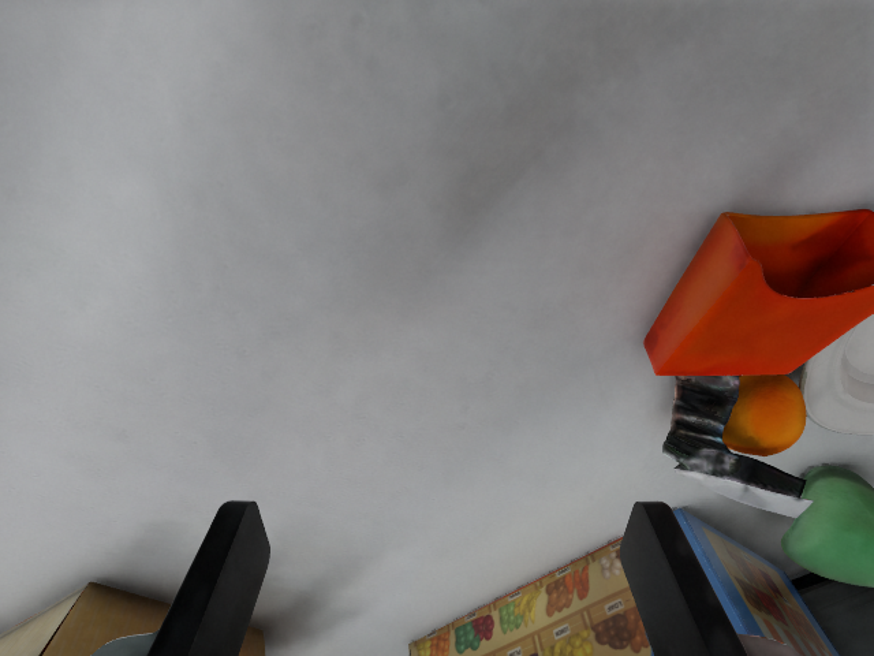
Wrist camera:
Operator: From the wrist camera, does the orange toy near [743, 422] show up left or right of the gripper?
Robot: Right
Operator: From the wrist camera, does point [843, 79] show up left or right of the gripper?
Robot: Right
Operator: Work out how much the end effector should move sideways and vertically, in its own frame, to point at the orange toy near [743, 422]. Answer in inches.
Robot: Right 5.3 inches / down 1.8 inches
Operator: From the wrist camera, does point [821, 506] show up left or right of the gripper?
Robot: Right
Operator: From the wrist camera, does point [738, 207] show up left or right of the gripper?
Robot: Right
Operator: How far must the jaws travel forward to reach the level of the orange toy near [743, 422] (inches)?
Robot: 2.8 inches
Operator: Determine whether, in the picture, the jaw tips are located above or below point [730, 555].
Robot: Above
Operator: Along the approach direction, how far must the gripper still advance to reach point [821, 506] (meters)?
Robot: 0.098 meters
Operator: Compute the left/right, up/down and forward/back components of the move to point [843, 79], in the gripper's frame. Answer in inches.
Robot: Right 4.9 inches / up 3.5 inches / forward 3.2 inches
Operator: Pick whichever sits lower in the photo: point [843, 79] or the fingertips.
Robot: The fingertips
